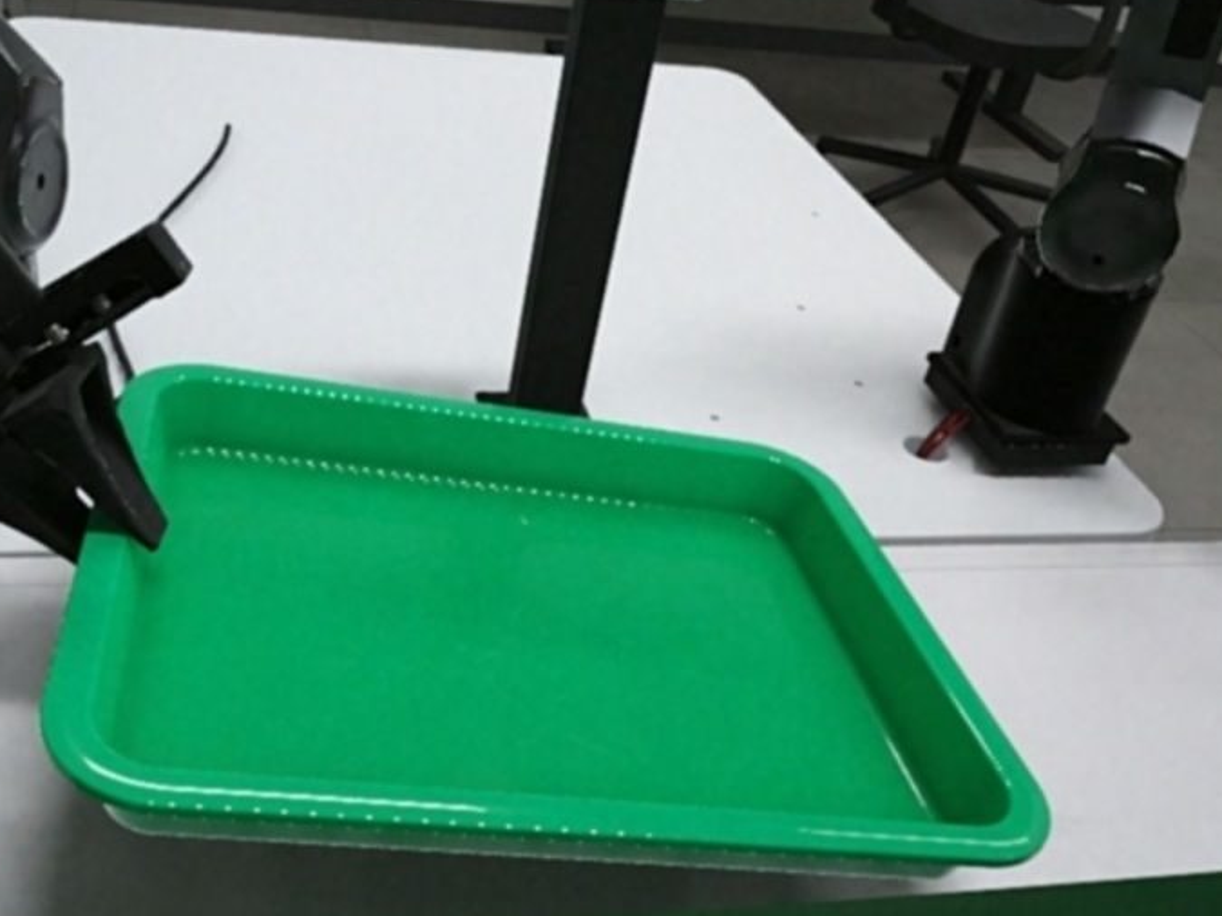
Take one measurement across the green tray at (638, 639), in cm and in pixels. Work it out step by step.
Actual size ~ 31.3 cm
Edge pixels: (68, 592), (944, 644)
Apparent size = sqrt((944 - 68)**2 + (644 - 592)**2) = 878 px
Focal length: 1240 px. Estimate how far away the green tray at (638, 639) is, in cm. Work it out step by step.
Depth = focal length * actual size / apparent size = 1240 * 31.3 / 878 = 44.2 cm
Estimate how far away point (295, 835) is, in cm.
35.5
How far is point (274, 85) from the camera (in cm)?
102.2
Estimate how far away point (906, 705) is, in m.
0.461
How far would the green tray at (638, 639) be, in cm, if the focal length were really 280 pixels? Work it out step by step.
Depth = focal length * actual size / apparent size = 280 * 31.3 / 878 = 10.0 cm
